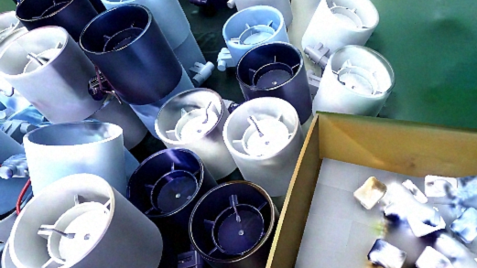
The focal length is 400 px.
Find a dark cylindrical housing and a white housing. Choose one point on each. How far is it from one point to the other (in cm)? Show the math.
Dark cylindrical housing: at (139, 67), depth ~ 29.3 cm
White housing: at (351, 6), depth ~ 38.9 cm
Difference in the image plane ~ 18.6 cm
Depth difference = 38.9 - 29.3 = 9.6 cm
Distance = sqrt(difference in the image plane**2 + depth difference**2) = sqrt(18.6**2 + 9.6**2) = 20.9 cm
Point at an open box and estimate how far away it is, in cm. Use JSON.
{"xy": [359, 139], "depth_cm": 29.1}
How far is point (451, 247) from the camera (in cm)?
26.2
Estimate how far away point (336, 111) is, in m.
0.323
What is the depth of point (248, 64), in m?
0.342
